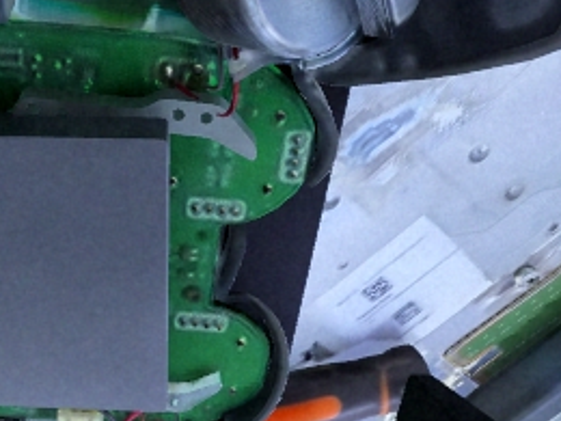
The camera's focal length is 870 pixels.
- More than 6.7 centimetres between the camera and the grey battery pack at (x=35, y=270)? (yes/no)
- yes
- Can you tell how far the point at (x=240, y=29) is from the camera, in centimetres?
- 10 centimetres
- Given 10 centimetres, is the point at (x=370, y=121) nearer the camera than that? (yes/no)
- no
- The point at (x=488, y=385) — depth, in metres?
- 0.25 metres
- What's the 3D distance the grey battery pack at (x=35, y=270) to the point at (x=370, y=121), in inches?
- 3 inches
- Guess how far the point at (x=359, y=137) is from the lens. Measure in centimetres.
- 18 centimetres
